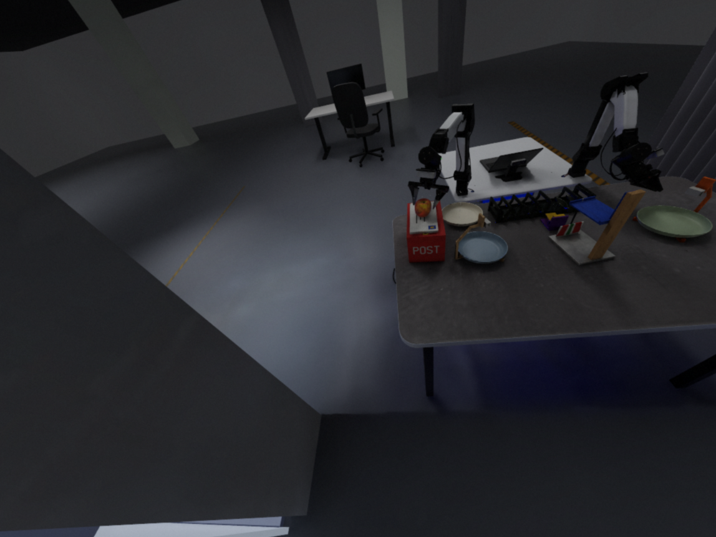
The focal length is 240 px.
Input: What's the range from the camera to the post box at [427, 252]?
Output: ~96.7 centimetres
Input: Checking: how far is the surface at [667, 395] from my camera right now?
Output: ~106.1 centimetres
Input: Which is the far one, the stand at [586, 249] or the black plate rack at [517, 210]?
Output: the black plate rack
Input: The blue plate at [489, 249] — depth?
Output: ~95.8 centimetres
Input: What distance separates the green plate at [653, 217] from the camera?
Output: ~87.4 centimetres
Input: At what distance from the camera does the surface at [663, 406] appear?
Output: ~103.9 centimetres
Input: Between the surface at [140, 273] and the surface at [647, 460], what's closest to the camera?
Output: the surface at [140, 273]
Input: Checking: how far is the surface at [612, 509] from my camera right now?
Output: ~88.9 centimetres
